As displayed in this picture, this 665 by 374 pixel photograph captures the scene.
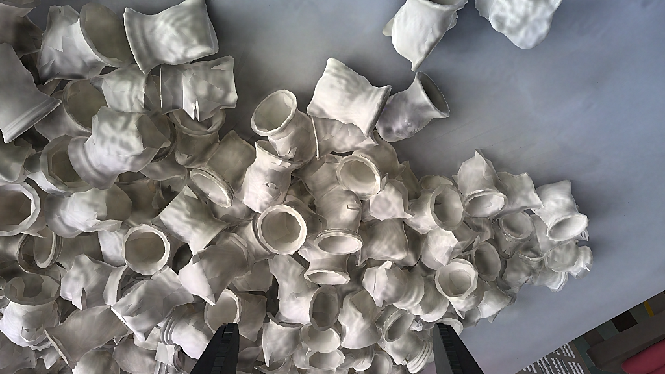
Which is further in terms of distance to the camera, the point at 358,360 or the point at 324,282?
the point at 358,360

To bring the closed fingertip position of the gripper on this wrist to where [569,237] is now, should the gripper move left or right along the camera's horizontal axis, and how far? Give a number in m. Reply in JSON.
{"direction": "right", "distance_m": 0.144}

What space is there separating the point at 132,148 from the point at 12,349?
0.545ft

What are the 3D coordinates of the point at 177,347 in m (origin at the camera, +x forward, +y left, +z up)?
(0.255, 0.086, -0.089)

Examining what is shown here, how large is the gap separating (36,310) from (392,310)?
18.7cm

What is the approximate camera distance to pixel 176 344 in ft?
0.837

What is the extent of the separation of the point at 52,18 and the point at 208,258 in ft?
0.377

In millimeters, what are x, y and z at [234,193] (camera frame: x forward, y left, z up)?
(227, 49, -3)

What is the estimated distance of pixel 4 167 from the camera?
18.5 cm

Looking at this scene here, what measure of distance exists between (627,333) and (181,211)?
1137 mm

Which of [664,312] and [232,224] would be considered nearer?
[232,224]

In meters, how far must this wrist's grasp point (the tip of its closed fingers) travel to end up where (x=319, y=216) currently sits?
0.133

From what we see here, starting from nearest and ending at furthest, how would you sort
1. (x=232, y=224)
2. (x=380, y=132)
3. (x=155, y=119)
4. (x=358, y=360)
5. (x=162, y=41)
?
(x=162, y=41) → (x=155, y=119) → (x=380, y=132) → (x=232, y=224) → (x=358, y=360)

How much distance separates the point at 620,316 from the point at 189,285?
1.404m

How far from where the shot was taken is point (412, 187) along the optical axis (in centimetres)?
24.7

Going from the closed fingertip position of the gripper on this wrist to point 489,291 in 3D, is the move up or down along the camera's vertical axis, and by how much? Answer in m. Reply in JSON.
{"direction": "down", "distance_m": 0.041}

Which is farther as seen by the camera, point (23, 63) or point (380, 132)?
point (380, 132)

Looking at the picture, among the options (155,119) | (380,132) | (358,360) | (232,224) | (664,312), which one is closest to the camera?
(155,119)

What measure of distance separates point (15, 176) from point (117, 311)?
7.3 centimetres

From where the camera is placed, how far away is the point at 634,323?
1245mm

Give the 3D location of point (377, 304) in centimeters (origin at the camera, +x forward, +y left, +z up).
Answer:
(24.7, -2.4, -6.3)

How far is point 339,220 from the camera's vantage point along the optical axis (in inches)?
8.91

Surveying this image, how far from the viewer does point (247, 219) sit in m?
0.242

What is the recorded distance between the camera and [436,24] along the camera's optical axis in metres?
0.178

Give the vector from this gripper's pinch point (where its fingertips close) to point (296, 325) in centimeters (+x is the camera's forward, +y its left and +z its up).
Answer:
(15.6, 2.1, -4.7)

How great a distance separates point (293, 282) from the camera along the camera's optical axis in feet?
0.817

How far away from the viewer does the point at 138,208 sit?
22.2 centimetres
